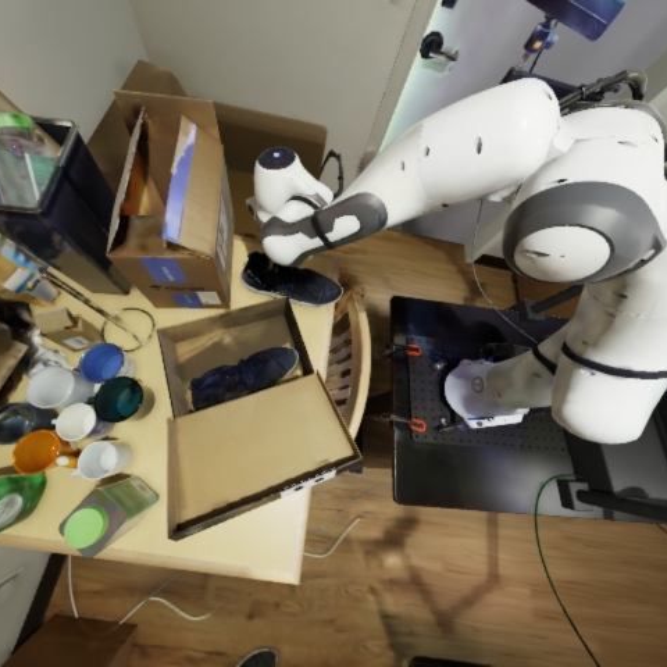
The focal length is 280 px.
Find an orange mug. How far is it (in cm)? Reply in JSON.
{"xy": [53, 455], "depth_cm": 64.9}
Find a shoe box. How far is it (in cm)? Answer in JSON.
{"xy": [260, 432], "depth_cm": 57.1}
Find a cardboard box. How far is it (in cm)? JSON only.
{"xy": [168, 164], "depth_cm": 72.2}
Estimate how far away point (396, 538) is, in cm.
135.9
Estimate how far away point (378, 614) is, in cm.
125.0
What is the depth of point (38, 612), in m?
1.10
